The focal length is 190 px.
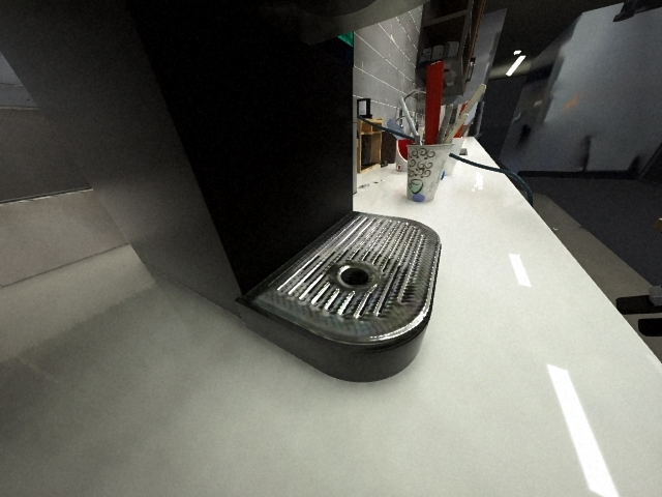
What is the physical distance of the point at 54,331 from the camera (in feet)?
0.586

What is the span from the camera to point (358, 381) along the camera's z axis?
0.409ft

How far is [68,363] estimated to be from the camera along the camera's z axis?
150 millimetres

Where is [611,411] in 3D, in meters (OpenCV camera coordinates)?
(0.157, 0.091, 0.107)

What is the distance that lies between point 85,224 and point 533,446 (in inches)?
20.88

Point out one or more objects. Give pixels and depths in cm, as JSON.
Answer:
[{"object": "coffee maker drip tray", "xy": [372, 300], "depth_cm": 13.4}, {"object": "patterned paper cup", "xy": [423, 159], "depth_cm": 38.3}, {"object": "power cord", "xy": [490, 169], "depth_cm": 45.4}, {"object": "black coffee maker", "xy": [266, 111], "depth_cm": 13.0}]

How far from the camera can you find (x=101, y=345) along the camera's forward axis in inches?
6.42

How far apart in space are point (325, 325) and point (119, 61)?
169 mm

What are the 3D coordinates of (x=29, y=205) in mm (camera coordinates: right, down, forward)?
(-390, -56, 249)

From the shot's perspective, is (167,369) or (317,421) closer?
(317,421)

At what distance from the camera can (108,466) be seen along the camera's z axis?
0.100 m

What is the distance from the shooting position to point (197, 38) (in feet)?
0.297

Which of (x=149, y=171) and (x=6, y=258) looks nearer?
(x=149, y=171)

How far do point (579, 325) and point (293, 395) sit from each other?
8.93 inches

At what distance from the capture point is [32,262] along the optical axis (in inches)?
10.21

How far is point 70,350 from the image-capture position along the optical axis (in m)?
0.161

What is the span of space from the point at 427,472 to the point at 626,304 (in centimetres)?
32.4

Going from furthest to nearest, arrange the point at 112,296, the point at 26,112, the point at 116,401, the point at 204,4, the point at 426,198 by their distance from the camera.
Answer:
1. the point at 426,198
2. the point at 26,112
3. the point at 112,296
4. the point at 116,401
5. the point at 204,4
